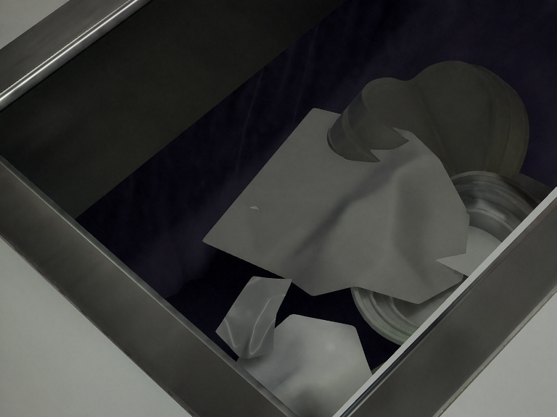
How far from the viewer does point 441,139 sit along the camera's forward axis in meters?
0.575

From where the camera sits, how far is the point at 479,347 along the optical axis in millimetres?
292

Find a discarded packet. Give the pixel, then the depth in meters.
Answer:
(250, 315), 0.518 meters

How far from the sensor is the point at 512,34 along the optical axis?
2.046 feet

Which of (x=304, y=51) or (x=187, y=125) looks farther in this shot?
(x=304, y=51)

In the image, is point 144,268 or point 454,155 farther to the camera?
point 144,268

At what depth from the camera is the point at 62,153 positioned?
15.32 inches

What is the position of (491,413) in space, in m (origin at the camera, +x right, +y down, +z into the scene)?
(0.054, 0.052, 0.283)

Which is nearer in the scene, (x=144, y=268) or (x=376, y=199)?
(x=376, y=199)

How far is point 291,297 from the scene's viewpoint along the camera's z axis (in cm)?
66.4

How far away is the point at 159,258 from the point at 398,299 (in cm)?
16.8

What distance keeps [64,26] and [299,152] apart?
21.9 cm

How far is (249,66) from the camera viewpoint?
448mm

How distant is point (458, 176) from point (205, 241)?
13.0cm

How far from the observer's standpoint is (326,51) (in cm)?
66.5

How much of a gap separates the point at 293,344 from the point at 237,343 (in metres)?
0.026

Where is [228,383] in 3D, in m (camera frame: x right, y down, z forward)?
(-0.013, 0.046, 0.291)

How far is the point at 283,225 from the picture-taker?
1.792ft
